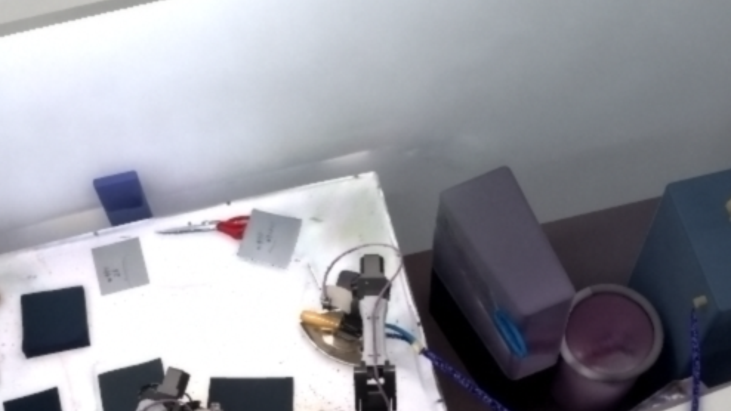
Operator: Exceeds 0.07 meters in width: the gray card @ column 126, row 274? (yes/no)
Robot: yes
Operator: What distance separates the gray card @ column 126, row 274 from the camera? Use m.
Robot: 3.20 meters
